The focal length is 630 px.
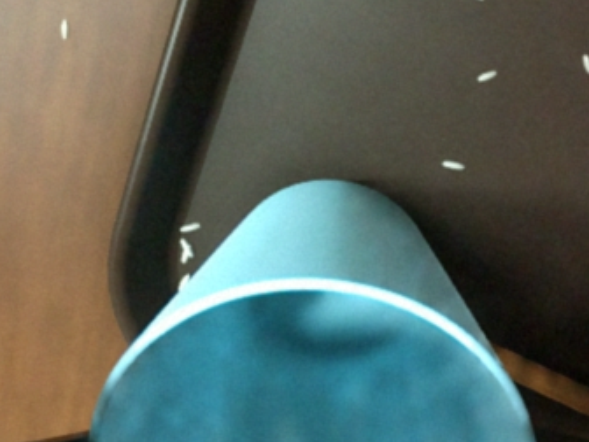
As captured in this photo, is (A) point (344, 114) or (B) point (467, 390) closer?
(B) point (467, 390)

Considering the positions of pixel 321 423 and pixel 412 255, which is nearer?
pixel 412 255

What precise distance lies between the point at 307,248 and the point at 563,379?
0.123 meters

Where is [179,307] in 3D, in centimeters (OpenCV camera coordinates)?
(-1.8, 1.3, 10.0)

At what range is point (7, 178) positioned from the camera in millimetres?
190

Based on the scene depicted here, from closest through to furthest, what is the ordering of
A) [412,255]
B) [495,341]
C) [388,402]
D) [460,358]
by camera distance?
[412,255] < [460,358] < [388,402] < [495,341]

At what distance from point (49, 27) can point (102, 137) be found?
0.032 meters

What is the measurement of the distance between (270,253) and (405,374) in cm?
7.8

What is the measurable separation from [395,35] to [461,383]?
8.9cm

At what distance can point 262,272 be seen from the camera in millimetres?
100

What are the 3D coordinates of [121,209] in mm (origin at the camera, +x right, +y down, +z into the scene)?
(-45, -3, 170)

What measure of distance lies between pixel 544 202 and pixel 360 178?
0.054 meters

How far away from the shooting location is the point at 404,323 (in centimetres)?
18.4

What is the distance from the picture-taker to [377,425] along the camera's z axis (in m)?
0.162

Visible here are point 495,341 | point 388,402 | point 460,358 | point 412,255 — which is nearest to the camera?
point 412,255

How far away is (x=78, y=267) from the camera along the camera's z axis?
0.652ft

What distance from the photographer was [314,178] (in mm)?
179

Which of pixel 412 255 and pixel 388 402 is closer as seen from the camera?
pixel 412 255

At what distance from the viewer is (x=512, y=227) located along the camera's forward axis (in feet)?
0.590

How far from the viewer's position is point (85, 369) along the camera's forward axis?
212 millimetres

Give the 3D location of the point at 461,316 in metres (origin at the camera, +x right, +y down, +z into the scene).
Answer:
(0.028, 0.016, 0.103)

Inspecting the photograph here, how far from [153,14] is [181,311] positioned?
0.102 metres

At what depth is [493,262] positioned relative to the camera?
18.4cm
